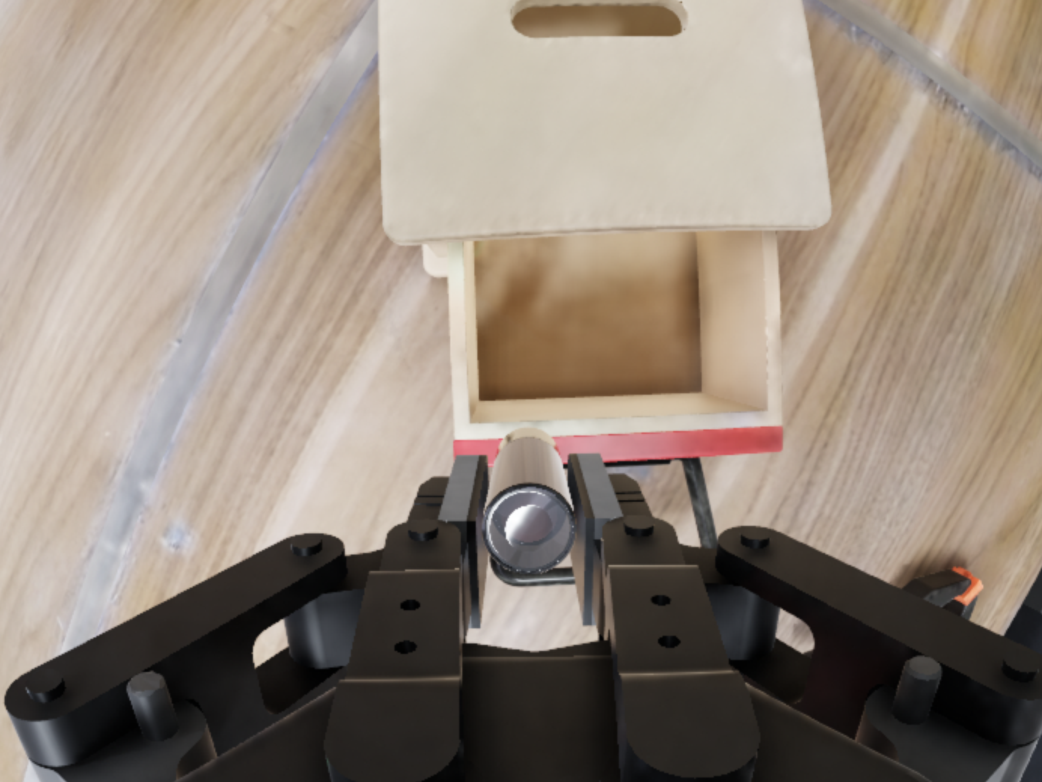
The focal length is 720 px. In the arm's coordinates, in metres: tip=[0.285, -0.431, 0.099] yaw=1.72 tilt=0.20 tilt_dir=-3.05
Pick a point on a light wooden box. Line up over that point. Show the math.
Light wooden box: at (560, 86)
Spot straight below the gripper: (523, 464)
Error right in the picture ≈ 0.015 m
Error up in the picture ≈ 0.119 m
Picture right, in the arm's axes = (cos(yaw), sin(yaw)) = (cos(1.72), sin(1.72)) = (-0.149, 0.989)
Picture up, in the arm's axes = (-sin(yaw), cos(yaw)) = (-0.989, -0.149)
Move = error right × picture right + error up × picture up = 0.015 × (-0.149, 0.989) + 0.119 × (-0.989, -0.149) = (-0.120, -0.003) m
Goal = tip + move = (0.285, -0.431) + (-0.120, -0.003) = (0.165, -0.434) m
Distance to move = √((-0.120)² + (-0.003)²) = 0.120 m
Lined up already (within 0.02 m)? 0.120 ≥ 0.02, so no
